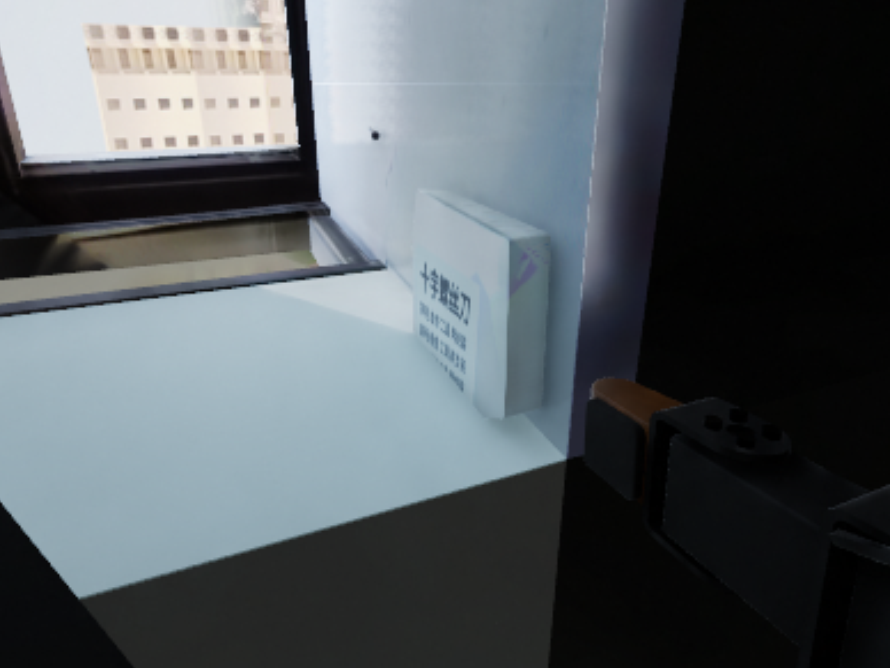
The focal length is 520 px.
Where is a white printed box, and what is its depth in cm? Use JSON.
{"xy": [480, 258], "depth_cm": 26.0}
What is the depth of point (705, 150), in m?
0.427
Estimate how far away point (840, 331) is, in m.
0.379
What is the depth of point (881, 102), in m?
0.486
